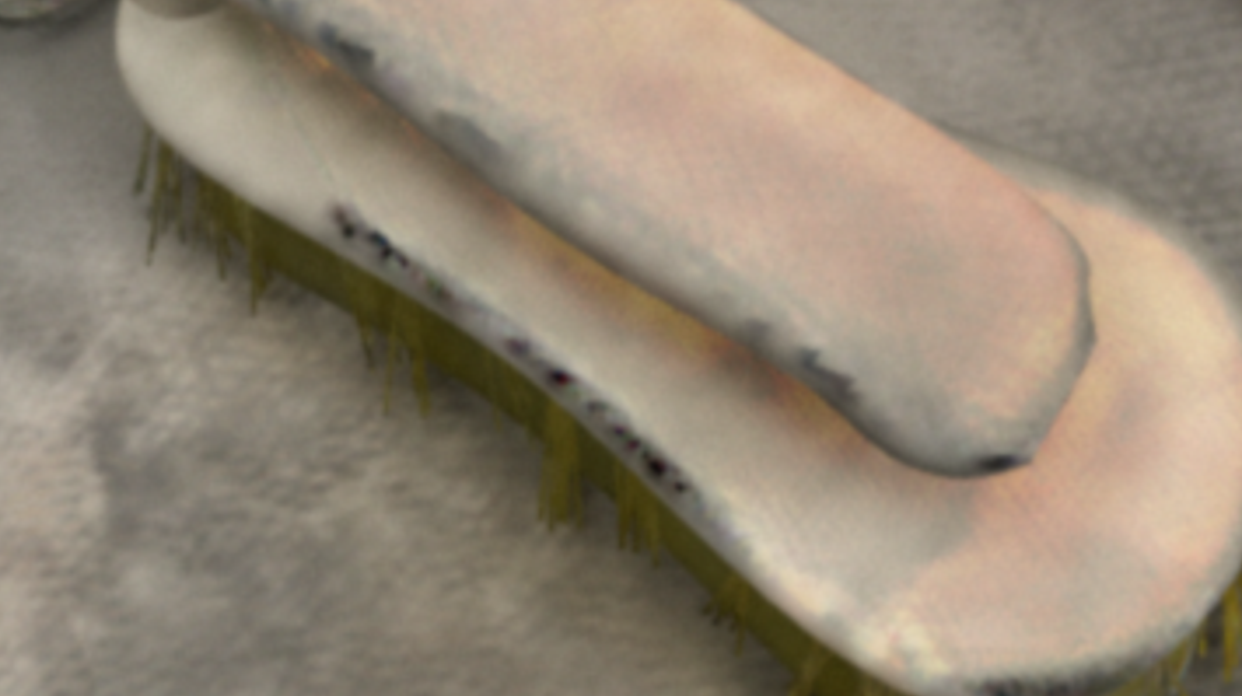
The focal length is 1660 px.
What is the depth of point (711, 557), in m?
0.188
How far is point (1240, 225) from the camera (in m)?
0.208
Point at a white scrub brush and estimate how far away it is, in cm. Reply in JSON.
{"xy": [1023, 365], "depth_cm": 13.1}
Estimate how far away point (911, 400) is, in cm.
13.0
